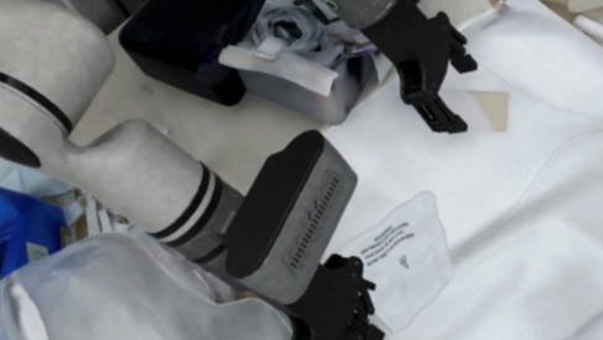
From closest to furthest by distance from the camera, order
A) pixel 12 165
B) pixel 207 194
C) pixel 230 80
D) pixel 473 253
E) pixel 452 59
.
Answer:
pixel 207 194
pixel 473 253
pixel 452 59
pixel 230 80
pixel 12 165

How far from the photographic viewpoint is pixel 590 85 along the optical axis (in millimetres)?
560

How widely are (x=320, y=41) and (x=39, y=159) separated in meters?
0.298

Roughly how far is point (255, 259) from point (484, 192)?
303 millimetres

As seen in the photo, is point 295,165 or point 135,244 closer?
point 295,165

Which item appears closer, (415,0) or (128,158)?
(128,158)

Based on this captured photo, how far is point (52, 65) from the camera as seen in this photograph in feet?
1.002

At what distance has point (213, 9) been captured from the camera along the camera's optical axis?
0.597 m

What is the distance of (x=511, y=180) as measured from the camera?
1.759 ft

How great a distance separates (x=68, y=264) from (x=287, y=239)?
230mm

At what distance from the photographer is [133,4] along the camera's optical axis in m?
0.928

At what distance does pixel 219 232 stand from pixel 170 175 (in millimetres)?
45

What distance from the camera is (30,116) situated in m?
0.296

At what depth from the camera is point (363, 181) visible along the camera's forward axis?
56.7 cm

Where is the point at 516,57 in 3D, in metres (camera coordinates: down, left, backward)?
(-0.115, -0.218, -0.592)

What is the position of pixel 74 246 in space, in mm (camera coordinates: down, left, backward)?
(62, 184, -466)

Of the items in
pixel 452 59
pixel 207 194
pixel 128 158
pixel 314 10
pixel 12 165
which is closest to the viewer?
pixel 128 158

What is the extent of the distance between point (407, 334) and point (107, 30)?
69.6 centimetres

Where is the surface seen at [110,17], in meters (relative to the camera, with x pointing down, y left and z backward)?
(-0.244, 0.308, -0.917)

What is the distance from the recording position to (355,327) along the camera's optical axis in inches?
18.83

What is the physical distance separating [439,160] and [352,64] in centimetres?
12.7

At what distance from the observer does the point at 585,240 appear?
1.647 ft

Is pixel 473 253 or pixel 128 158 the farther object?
pixel 473 253
